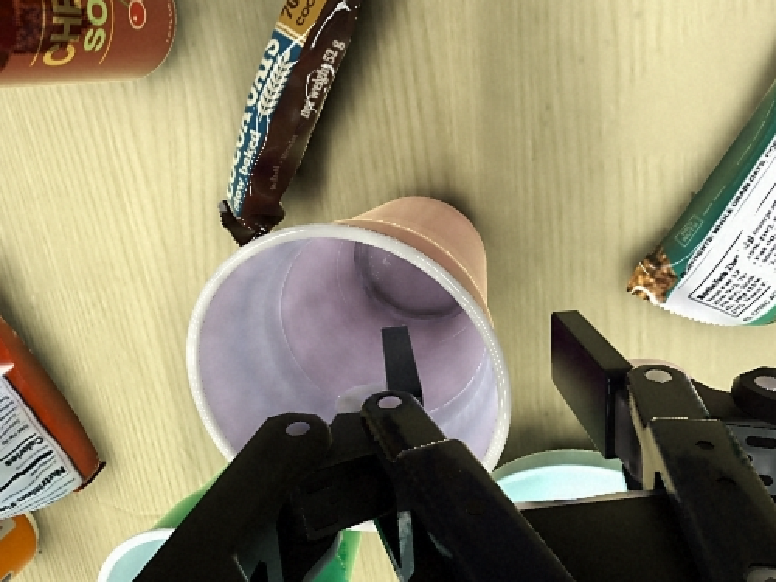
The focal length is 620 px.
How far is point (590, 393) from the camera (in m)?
0.14
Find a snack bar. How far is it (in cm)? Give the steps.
Pixel: (264, 171)
Opposite edges: (254, 79), (322, 105)
Apparent size = √((322 - 254)² + (105 - 79)²) = 73 px
Actual size ≈ 2.9 cm
Depth = focal length · actual size / apparent size = 620 · 2.9 / 73 = 24.6 cm
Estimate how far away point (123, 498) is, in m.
0.38
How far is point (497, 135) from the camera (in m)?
0.25
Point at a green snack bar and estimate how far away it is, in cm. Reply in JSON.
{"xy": [737, 224], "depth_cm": 21.6}
